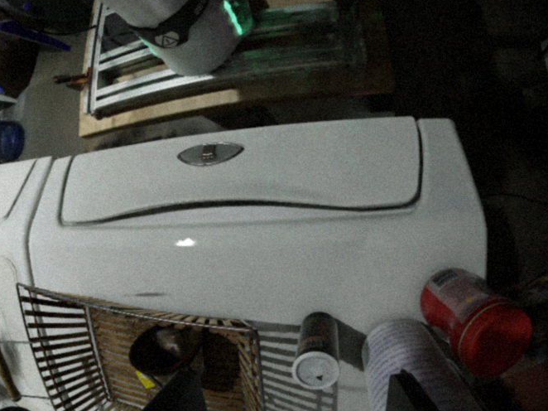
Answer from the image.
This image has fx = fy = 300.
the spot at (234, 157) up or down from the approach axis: up
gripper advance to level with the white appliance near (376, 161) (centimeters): 26.0
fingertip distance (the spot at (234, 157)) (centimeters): 32.6
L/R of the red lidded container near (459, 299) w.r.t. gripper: right
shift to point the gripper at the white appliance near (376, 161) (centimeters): right 9.0, up 12.9
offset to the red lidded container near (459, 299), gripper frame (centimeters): right 14.2, down 1.6, forward 15.5
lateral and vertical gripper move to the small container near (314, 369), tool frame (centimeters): right 1.2, down 7.3
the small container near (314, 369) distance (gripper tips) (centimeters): 17.4
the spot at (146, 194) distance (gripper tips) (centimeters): 35.5
